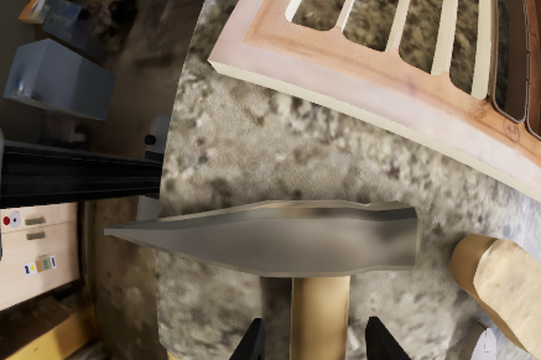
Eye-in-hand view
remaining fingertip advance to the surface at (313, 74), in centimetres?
3.6

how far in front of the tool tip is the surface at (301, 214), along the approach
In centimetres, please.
0.8

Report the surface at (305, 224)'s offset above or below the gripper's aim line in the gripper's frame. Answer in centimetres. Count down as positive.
-5.2

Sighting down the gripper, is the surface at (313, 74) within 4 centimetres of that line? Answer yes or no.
No.

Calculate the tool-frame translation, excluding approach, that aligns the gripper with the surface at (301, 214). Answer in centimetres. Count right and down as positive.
[-0.6, -5.4]

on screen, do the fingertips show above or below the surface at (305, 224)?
Below.

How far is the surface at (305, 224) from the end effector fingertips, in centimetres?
5.3

